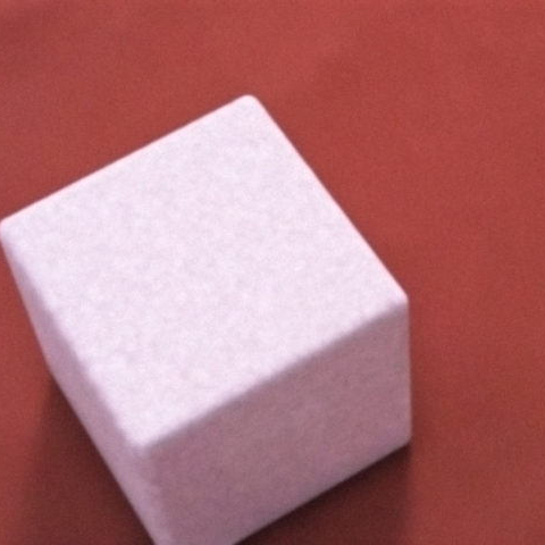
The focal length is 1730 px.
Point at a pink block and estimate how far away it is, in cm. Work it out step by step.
Location: (219, 261)
Edges: (125, 157), (320, 492)
Size in pixels = √((320 - 125)² + (492 - 157)²) = 388 px
True size ≈ 8.0 cm
Distance = focal length × true size / size in pixels = 1730 × 8.0 / 388 = 35.7 cm
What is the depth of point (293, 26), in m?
0.431
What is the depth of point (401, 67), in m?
0.423
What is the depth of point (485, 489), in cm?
36.1
